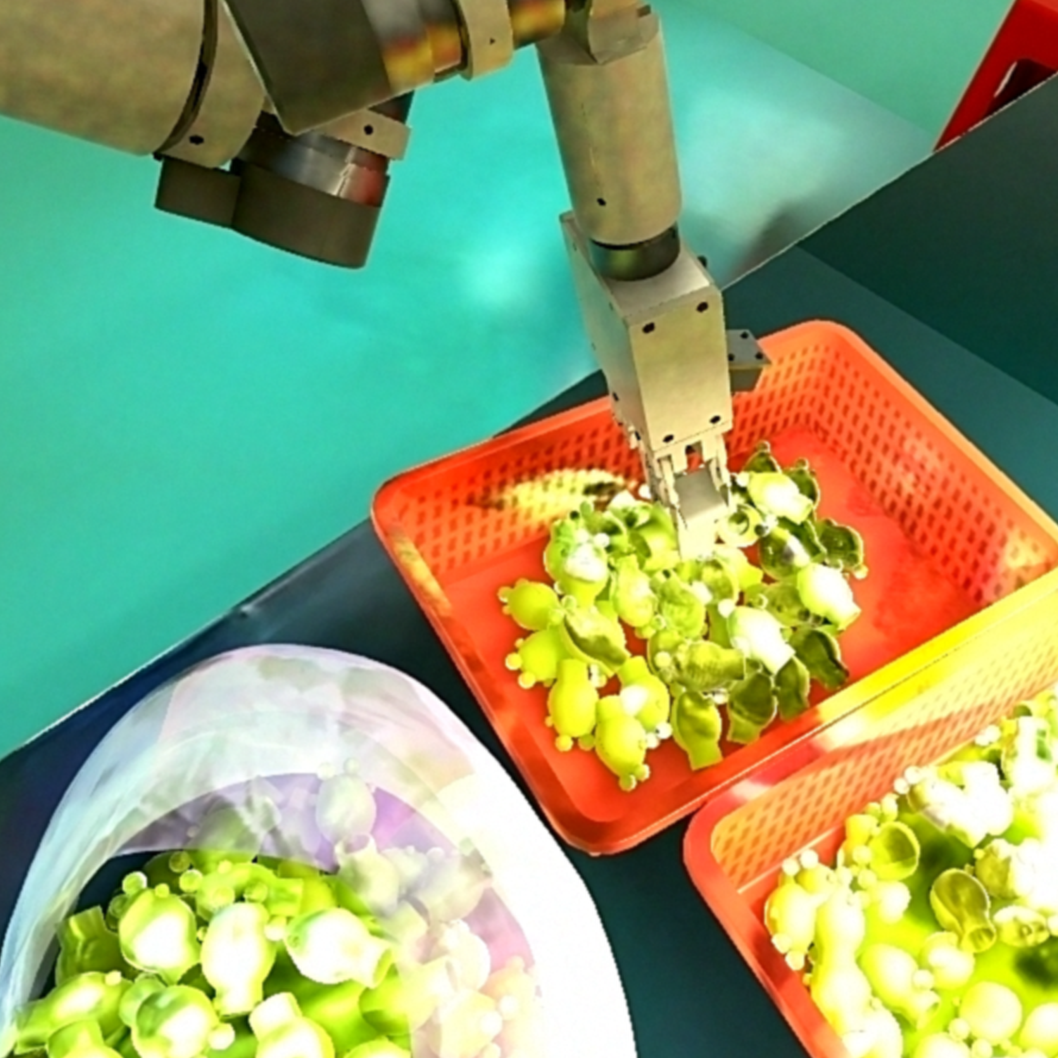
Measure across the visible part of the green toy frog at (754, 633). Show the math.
Actual size ≈ 5.8 cm
Endpoints: (721, 600), (785, 664)
Size in pixels = √((785 − 721)² + (664 − 600)²) = 91 px
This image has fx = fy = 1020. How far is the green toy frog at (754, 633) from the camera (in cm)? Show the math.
Distance = focal length × actual size / size in pixels = 1020 × 5.8 / 91 = 65.0 cm
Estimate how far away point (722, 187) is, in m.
2.376
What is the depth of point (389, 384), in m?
1.873
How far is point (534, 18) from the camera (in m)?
0.304
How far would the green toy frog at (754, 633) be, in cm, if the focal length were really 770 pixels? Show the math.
Distance = focal length × actual size / size in pixels = 770 × 5.8 / 91 = 49.1 cm
